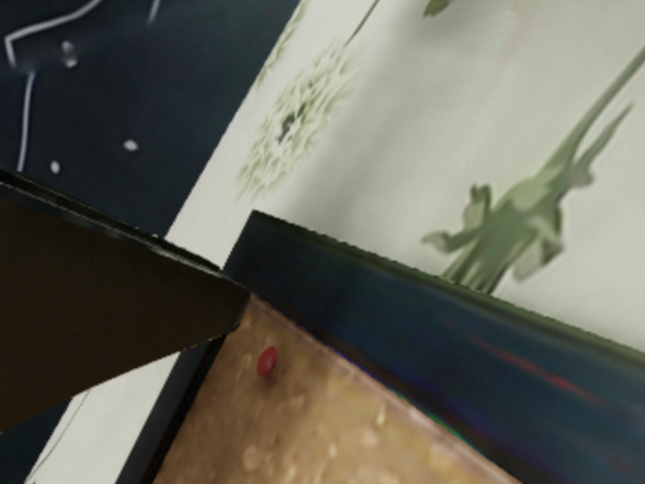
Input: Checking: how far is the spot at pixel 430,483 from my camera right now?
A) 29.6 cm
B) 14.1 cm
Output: B
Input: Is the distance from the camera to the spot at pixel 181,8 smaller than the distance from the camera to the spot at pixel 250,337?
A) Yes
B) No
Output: B
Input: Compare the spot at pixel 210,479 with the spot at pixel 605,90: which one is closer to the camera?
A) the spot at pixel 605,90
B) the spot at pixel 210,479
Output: A
